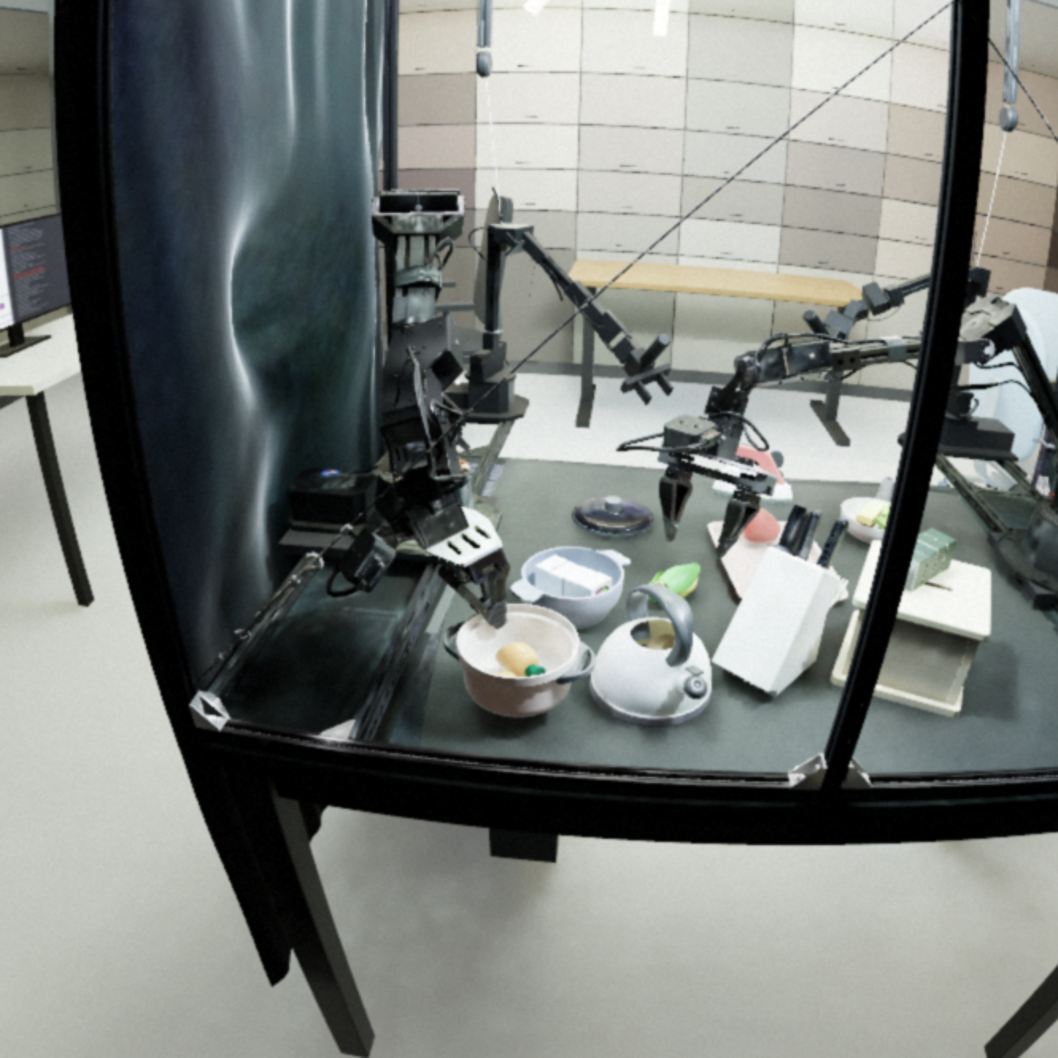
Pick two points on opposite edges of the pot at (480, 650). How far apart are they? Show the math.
Real size ≈ 12.0 cm
Edges: (465, 685), (575, 629)
Apparent size = √((575 − 465)² + (685 − 629)²) = 123 px
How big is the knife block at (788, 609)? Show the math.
Real size ≈ 13.7 cm
Edges: (752, 684), (811, 564)
Apparent size = √((811 − 752)² + (684 − 564)²) = 134 px
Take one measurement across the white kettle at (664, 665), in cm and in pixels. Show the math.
Real size ≈ 11.7 cm
Edges: (608, 636), (711, 689)
Apparent size = √((711 − 608)² + (689 − 636)²) = 116 px
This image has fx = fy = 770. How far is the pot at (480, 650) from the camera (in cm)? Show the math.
Depth = focal length × real size ÷ apparent size = 770 × 12.0 ÷ 123 = 75.1 cm
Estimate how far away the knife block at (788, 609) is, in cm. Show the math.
Depth = focal length × real size ÷ apparent size = 770 × 13.7 ÷ 134 = 78.7 cm
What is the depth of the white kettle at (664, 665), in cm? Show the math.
Depth = focal length × real size ÷ apparent size = 770 × 11.7 ÷ 116 = 77.7 cm
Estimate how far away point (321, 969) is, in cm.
87.4
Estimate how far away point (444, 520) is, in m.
0.694
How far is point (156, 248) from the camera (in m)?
0.568
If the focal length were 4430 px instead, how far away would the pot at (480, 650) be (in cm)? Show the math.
Depth = focal length × real size ÷ apparent size = 4430 × 12.0 ÷ 123 = 432.2 cm
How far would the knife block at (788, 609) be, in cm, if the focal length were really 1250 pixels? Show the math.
Depth = focal length × real size ÷ apparent size = 1250 × 13.7 ÷ 134 = 127.8 cm
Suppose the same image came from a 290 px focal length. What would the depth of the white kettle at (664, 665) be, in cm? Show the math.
Depth = focal length × real size ÷ apparent size = 290 × 11.7 ÷ 116 = 29.2 cm
